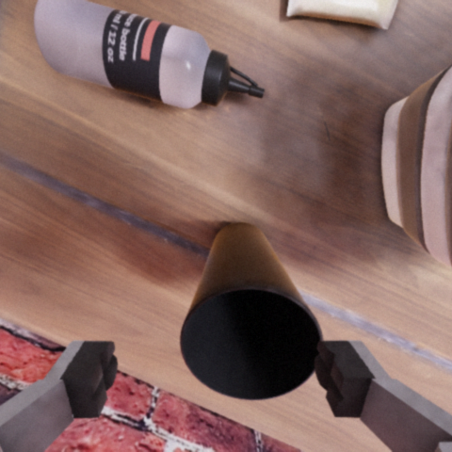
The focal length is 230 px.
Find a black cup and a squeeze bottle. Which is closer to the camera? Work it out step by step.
Black cup: pixel (245, 298), depth ≈ 26.2 cm
Squeeze bottle: pixel (112, 35), depth ≈ 19.4 cm
Compare the depths: 19.4 < 26.2
Closer: squeeze bottle
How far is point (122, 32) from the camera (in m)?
0.19
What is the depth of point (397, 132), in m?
0.22
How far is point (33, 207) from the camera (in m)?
0.32
